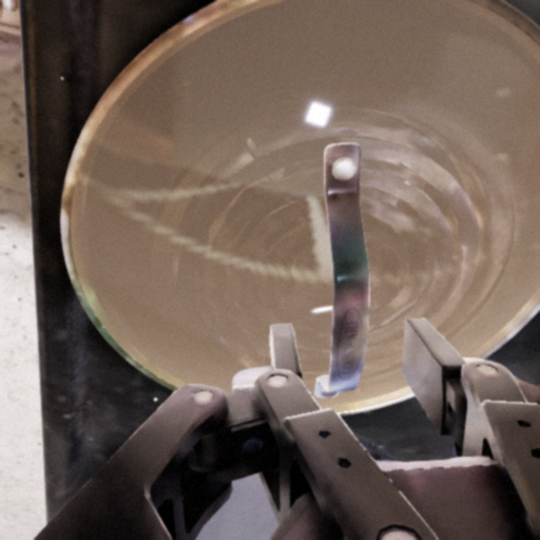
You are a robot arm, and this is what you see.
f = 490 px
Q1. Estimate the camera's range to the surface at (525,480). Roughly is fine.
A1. 8 centimeters

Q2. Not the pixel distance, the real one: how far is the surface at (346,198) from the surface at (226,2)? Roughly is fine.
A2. 8 centimeters

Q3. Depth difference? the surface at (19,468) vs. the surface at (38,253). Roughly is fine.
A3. 18 centimeters

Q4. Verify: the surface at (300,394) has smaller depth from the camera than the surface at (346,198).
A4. yes

